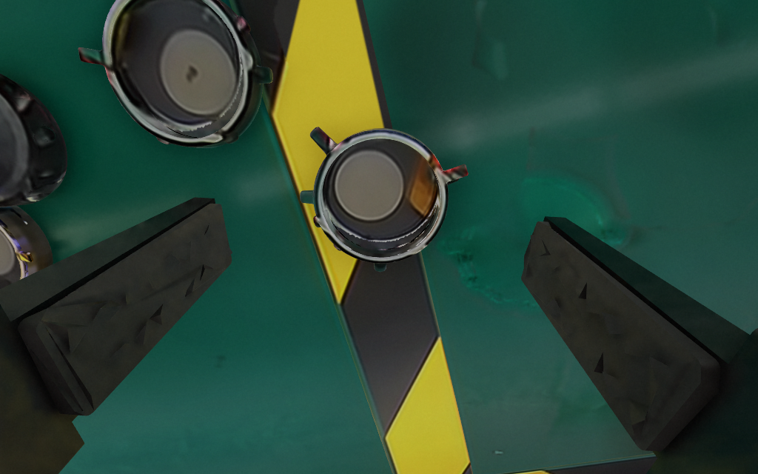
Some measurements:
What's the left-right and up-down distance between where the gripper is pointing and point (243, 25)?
0.042 m to the left, 0.049 m up

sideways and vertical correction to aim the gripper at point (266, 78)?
0.037 m to the left, 0.035 m up

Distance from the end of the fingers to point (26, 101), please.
~0.133 m

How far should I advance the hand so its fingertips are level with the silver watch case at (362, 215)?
~0.045 m

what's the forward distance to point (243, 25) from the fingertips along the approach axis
~0.048 m

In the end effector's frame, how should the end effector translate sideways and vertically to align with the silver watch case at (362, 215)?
0.007 m to the left, 0.011 m down

